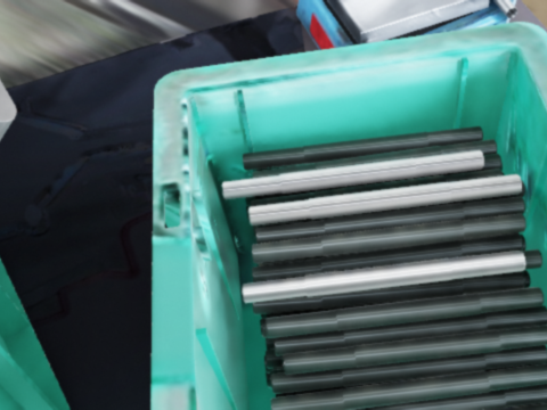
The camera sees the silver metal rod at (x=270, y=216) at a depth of 35.8 centimeters.
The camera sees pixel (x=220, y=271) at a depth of 39.5 centimeters.
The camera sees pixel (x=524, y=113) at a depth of 37.5 centimeters.
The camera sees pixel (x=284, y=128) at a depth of 40.5 centimeters.
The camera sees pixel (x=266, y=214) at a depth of 35.8 centimeters.
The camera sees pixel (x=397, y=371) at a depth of 35.0 centimeters.
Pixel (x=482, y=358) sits 34.9 centimeters from the camera.
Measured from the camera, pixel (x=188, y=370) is 28.2 centimeters away.
